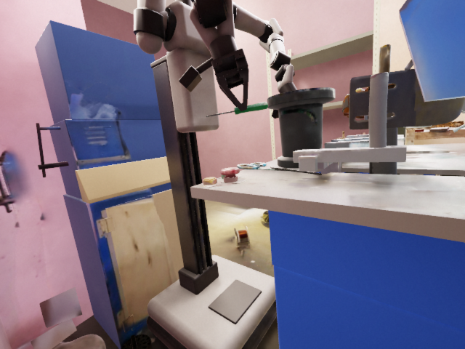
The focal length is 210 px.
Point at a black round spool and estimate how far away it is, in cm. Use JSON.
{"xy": [292, 110], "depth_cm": 49.1}
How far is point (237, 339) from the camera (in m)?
0.76
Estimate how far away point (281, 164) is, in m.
0.54
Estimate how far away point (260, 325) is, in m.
0.88
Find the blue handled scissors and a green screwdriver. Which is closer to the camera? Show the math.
Blue handled scissors: at (255, 166), depth: about 54.5 cm
Green screwdriver: at (256, 105), depth: about 44.7 cm
Compare the depths: 44.7 < 54.5
Closer to the camera: green screwdriver
